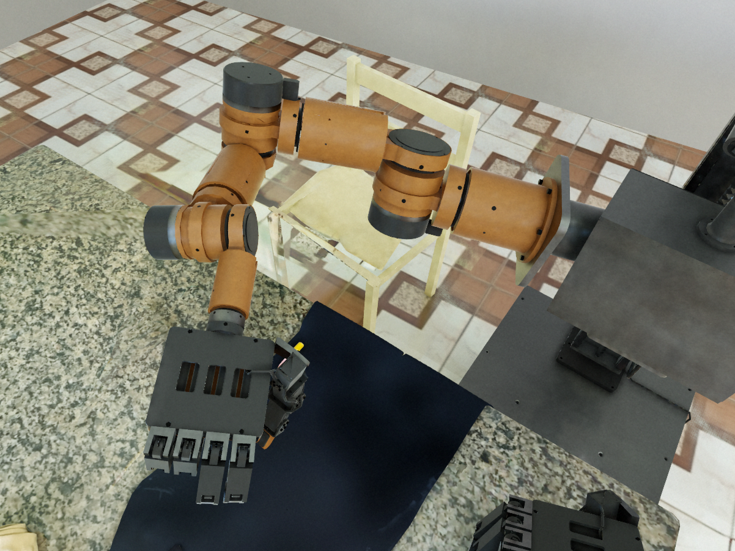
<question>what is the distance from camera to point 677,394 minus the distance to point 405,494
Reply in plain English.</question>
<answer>62.3 centimetres.</answer>
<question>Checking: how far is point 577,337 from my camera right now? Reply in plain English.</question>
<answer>I'd say 133.8 centimetres.</answer>
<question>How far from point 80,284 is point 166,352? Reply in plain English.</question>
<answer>About 50.0 centimetres.</answer>
